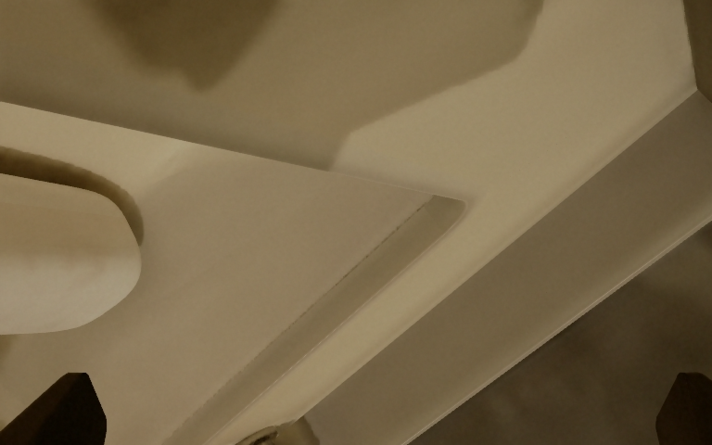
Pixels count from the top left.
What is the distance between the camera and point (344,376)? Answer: 47.4 cm.
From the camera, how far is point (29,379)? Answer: 44.4 cm.
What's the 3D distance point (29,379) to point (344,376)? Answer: 21.8 cm.
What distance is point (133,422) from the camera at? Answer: 41.4 cm.
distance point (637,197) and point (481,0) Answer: 27.4 cm.
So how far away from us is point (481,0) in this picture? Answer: 16.1 cm.
